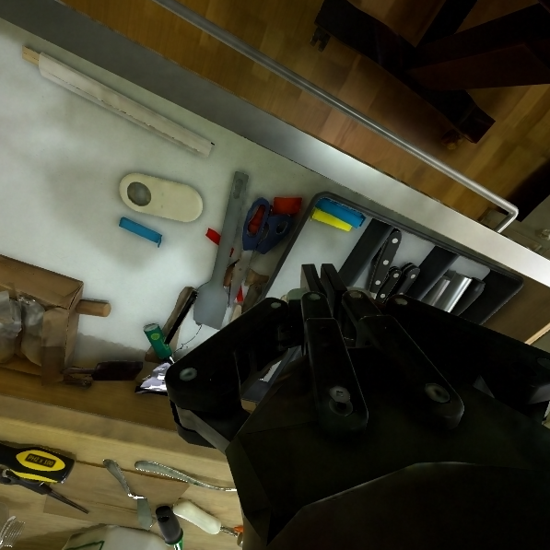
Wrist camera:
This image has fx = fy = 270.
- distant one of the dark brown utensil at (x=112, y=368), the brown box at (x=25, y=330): the dark brown utensil
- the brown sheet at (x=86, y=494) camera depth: 383 mm
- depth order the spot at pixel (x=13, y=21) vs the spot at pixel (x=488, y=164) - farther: the spot at pixel (x=488, y=164)
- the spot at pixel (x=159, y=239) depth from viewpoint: 373 mm
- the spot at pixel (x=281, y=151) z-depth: 186 mm
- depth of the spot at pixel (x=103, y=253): 395 mm
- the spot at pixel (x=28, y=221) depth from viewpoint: 366 mm
